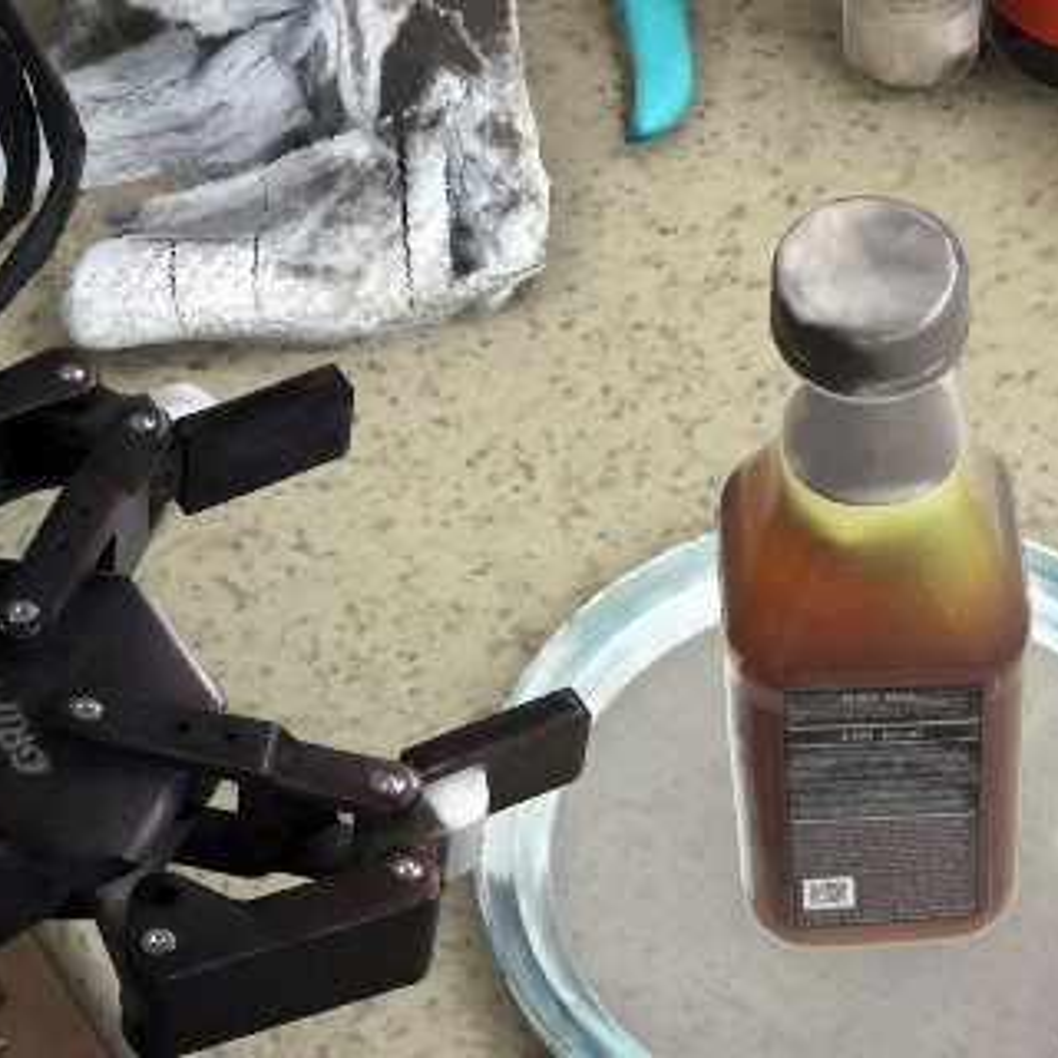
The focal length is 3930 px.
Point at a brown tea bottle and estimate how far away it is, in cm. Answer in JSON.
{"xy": [894, 610], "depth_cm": 83.9}
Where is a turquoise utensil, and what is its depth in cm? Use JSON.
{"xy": [662, 41], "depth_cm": 111.3}
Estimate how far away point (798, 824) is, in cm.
89.5
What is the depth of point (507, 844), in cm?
96.6
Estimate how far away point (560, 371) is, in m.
1.060
